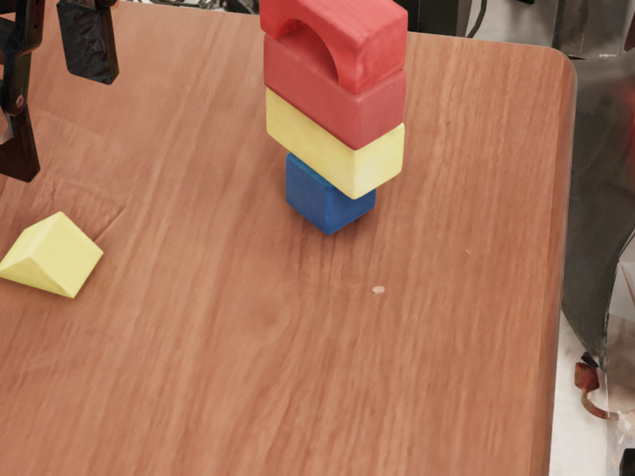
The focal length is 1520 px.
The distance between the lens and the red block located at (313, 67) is 63.5 centimetres.
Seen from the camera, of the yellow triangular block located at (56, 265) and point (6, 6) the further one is the yellow triangular block located at (56, 265).
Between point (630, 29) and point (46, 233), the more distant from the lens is point (630, 29).
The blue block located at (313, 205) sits 68.6 centimetres from the camera.
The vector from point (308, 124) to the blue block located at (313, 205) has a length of 4.3 centimetres.
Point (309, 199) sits 68.7 centimetres from the camera.
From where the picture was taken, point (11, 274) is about 66.7 centimetres away.
